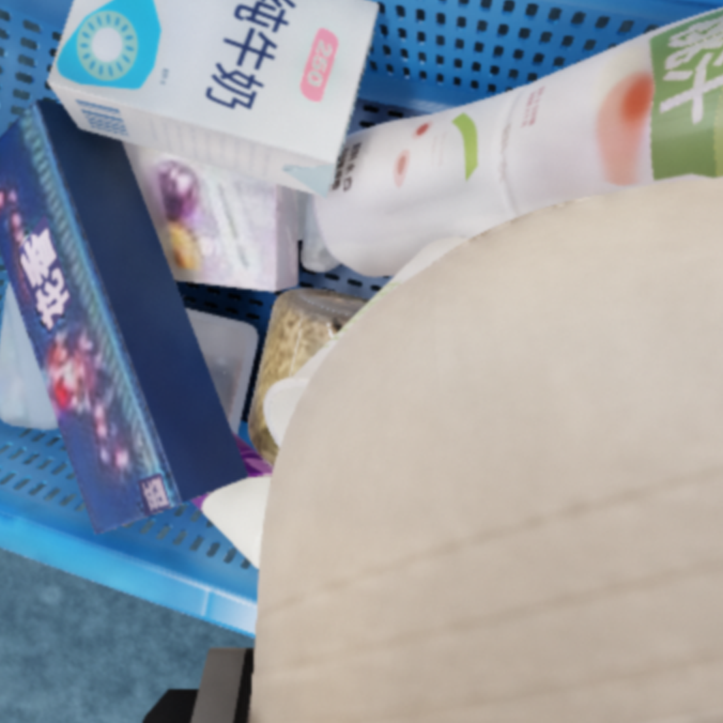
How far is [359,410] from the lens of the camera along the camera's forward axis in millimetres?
76

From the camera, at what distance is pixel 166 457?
0.827 ft

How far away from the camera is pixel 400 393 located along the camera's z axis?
0.07 meters

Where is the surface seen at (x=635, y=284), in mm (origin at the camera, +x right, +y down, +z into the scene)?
(25, -7, 66)

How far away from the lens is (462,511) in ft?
0.20

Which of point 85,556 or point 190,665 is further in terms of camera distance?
point 190,665

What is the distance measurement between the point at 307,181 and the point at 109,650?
314mm

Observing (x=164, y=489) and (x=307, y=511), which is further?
(x=164, y=489)

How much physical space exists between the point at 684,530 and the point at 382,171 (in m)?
0.23

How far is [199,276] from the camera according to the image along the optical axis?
30.4 cm

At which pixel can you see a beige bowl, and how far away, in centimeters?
(701, 404), 5.8 centimeters

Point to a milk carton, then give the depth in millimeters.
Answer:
(230, 68), 244 millimeters

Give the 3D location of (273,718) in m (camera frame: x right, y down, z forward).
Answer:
(-0.009, 0.037, 0.074)

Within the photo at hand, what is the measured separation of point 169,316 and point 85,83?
0.300ft

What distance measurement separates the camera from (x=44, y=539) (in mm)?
282

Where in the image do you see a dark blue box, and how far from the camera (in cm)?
(53, 246), 27.0 cm

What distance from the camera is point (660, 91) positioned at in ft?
0.63

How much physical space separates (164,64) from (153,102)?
0.047 feet

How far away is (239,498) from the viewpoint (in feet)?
0.92

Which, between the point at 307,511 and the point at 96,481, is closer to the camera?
the point at 307,511
